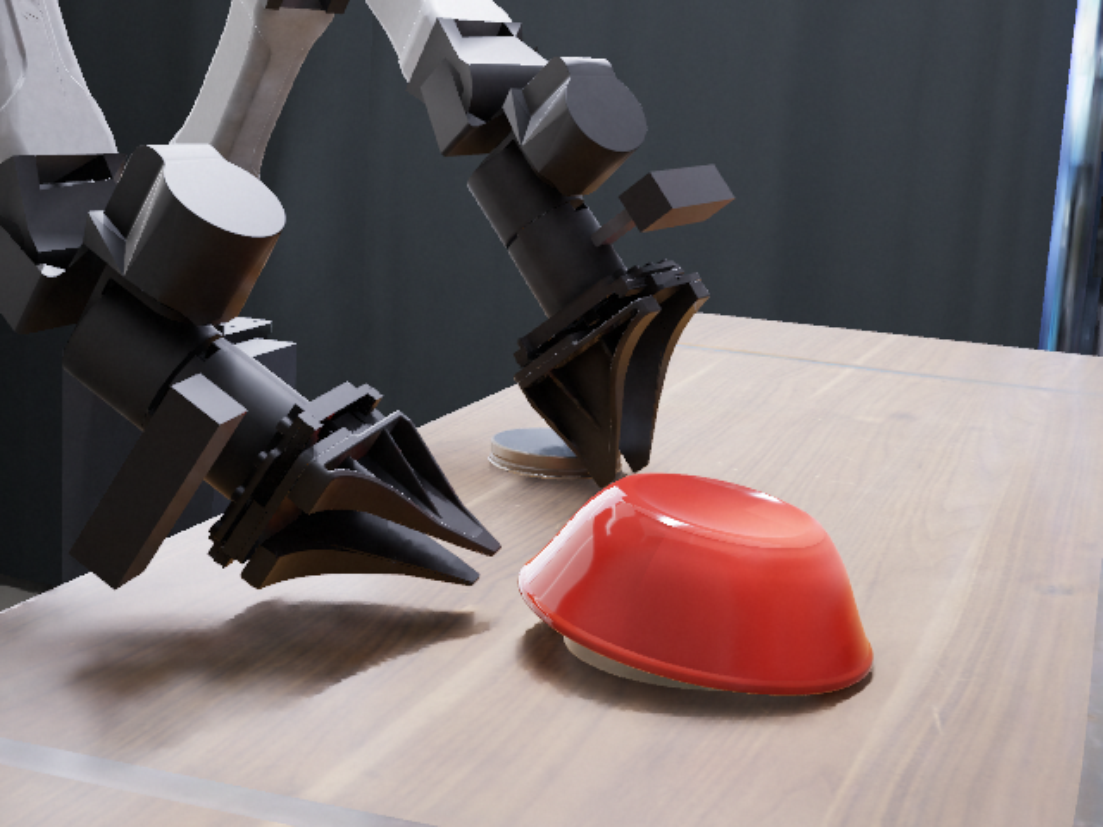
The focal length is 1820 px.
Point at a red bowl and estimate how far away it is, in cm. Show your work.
Location: (733, 569)
Endpoints: (548, 542), (861, 621)
Span in pixels = sqrt((861 - 548)^2 + (621 - 542)^2) = 323 px
Physical span: about 14.2 cm
Distance = focal length * physical span / span in pixels = 1820 * 14.2 / 323 = 80.0 cm
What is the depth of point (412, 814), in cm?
63.7
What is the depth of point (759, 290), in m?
2.944
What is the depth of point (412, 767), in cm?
67.7
